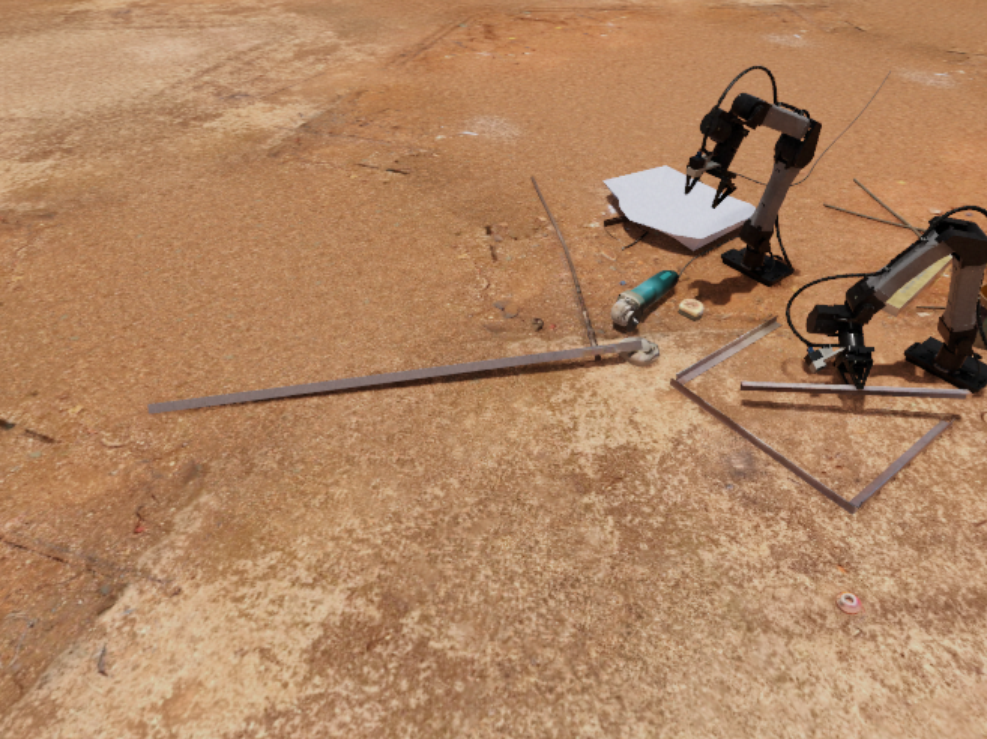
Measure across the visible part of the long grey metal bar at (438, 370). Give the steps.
Real span ≈ 124.6 cm
Endpoints: (148, 409), (641, 344)
Span in the image = √((641 − 148)² + (409 − 344)²) = 497 px
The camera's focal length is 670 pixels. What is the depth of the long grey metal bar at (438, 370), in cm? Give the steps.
Distance from the camera = focal length × real span ÷ span in the image = 670 × 124.6 ÷ 497 = 168.0 cm
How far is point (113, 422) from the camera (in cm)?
162.3
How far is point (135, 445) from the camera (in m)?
1.57
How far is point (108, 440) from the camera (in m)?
1.58
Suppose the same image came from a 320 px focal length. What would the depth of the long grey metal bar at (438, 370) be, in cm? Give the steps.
Distance from the camera = focal length × real span ÷ span in the image = 320 × 124.6 ÷ 497 = 80.2 cm
